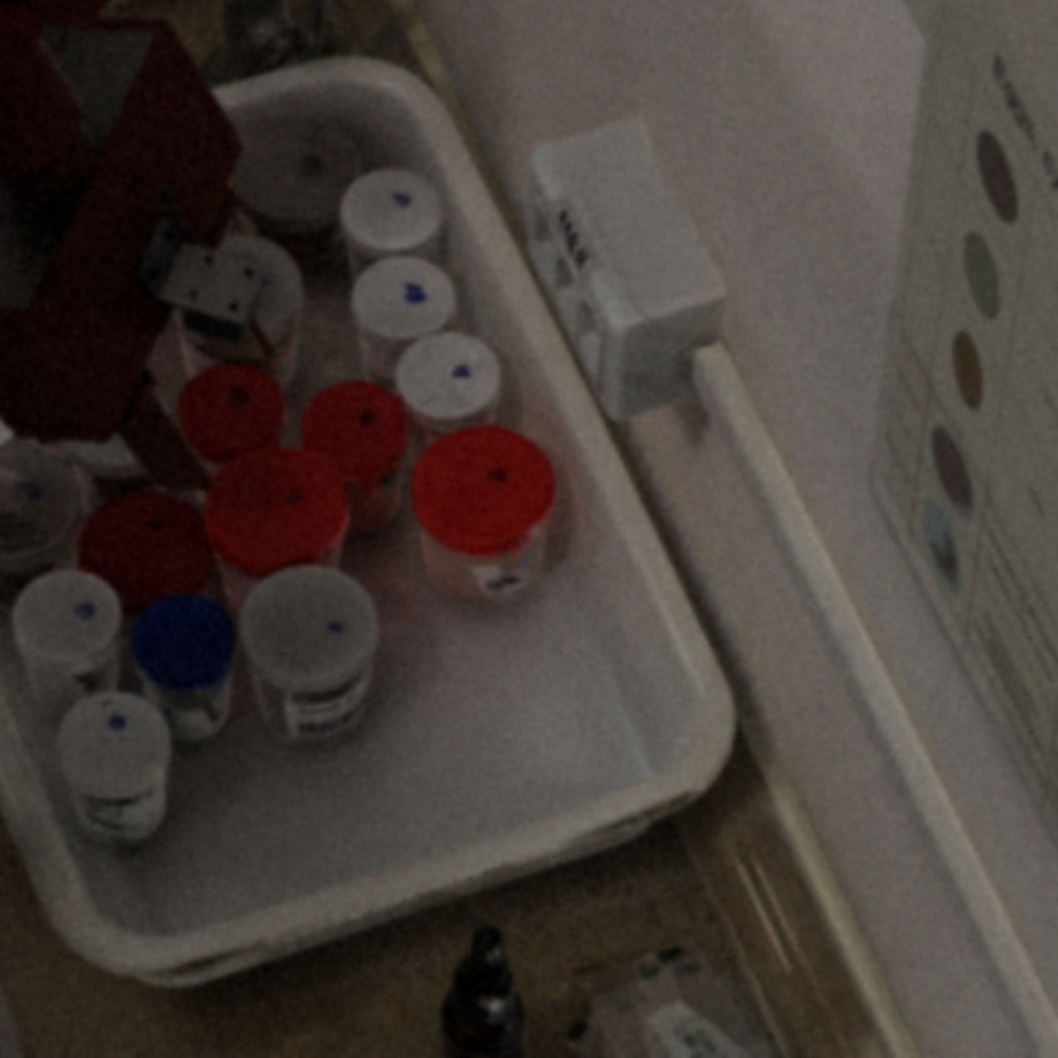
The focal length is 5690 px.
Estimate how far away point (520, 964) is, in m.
2.176
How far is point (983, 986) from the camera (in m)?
2.007
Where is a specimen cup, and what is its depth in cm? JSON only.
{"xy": [115, 826], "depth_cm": 218.8}
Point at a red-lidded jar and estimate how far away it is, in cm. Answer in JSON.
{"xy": [510, 575], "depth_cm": 224.5}
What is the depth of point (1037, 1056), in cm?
192.7
